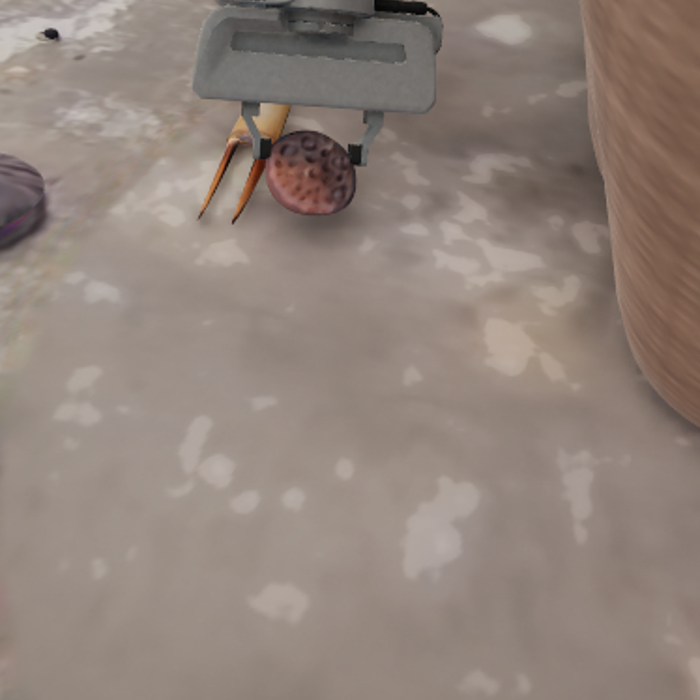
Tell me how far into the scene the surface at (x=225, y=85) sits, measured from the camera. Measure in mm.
825
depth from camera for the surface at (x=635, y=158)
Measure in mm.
627
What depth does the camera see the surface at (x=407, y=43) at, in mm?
840
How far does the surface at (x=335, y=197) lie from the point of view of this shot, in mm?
854
